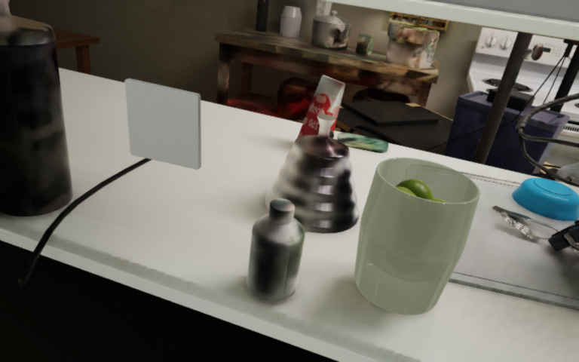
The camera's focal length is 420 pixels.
Find out if the steel pot @ (331, 26) is farther than 400 cm from the camera
(yes/no)
Answer: No
For this image, determine the depth of the small bottle @ (280, 280).
Answer: Approx. 47.2 cm
Estimate the camera's range to the blue bowl @ (546, 194).
Answer: Approx. 76.4 cm
The blue bowl @ (546, 194) is how far from the steel pot @ (331, 26)?
Answer: Approx. 177.4 cm
Nearer to camera: the spot at pixel (271, 59), or the spot at pixel (8, 138)?
Answer: The spot at pixel (8, 138)
